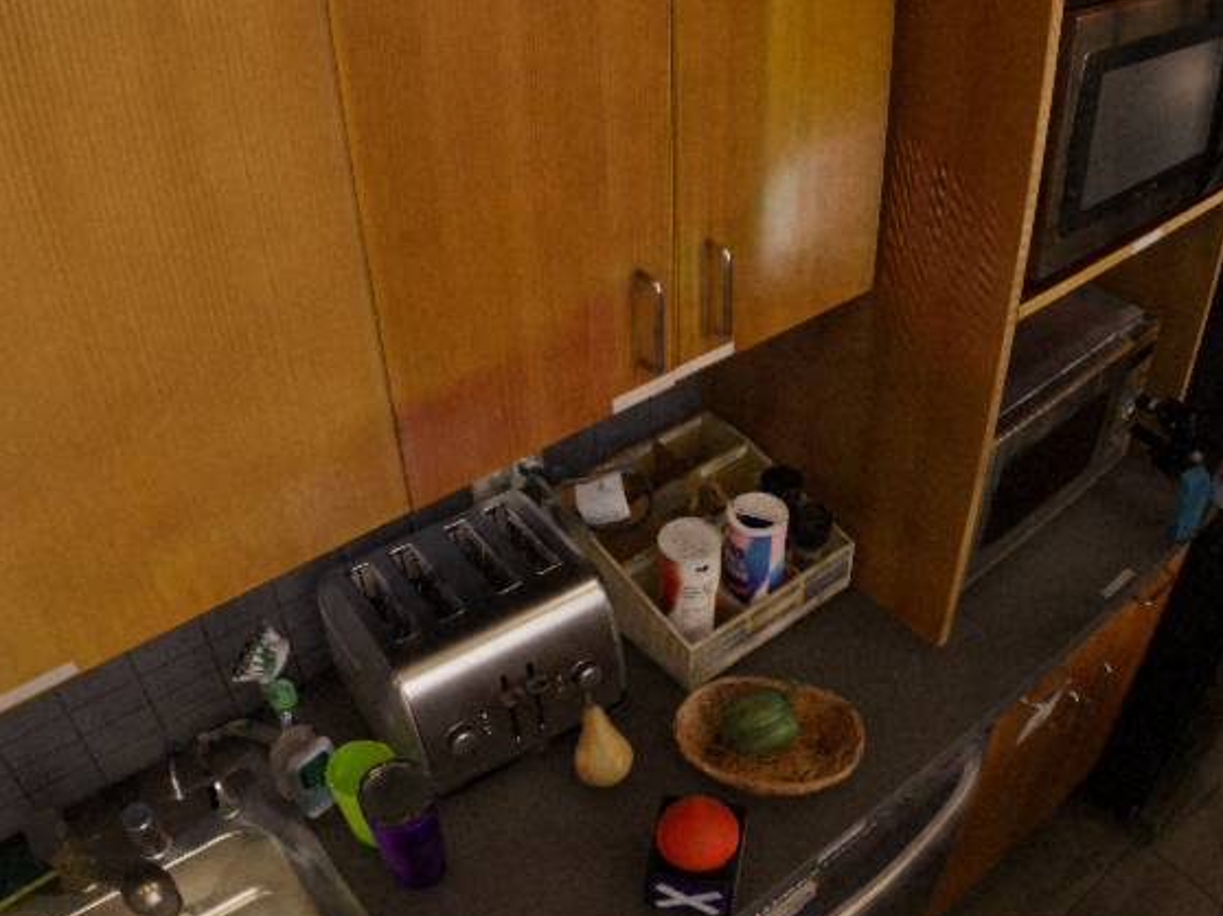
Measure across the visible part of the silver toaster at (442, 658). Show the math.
True size ≈ 33.9 cm
Opposite edges: (355, 702), (604, 577)
Apparent size = √((604 - 355)² + (702 - 577)²) = 279 px
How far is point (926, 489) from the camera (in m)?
1.348
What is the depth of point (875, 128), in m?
1.140
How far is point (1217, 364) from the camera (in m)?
1.572
